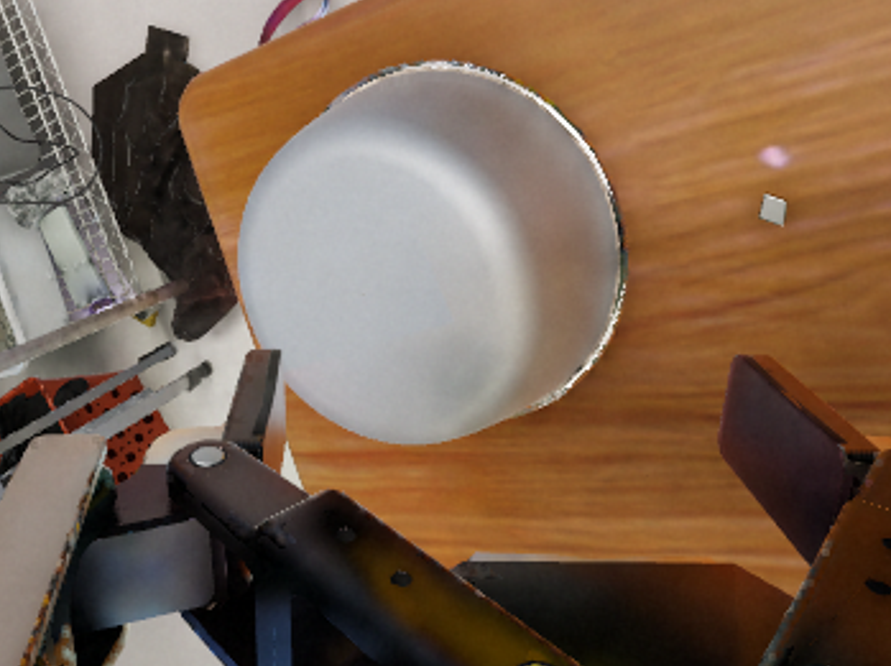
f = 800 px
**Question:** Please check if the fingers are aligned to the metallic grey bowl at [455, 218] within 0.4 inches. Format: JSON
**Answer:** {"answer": false}

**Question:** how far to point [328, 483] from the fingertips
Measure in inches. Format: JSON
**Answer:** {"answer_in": 6.3}

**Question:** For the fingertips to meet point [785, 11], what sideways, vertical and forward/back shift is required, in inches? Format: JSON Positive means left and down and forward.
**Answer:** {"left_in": -2.9, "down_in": -2.8, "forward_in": 1.9}

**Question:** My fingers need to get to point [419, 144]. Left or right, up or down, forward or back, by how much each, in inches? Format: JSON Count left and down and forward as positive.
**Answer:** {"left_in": 0.5, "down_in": -1.6, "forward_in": 1.7}

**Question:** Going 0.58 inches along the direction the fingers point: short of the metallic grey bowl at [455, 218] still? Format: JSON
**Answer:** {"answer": true}

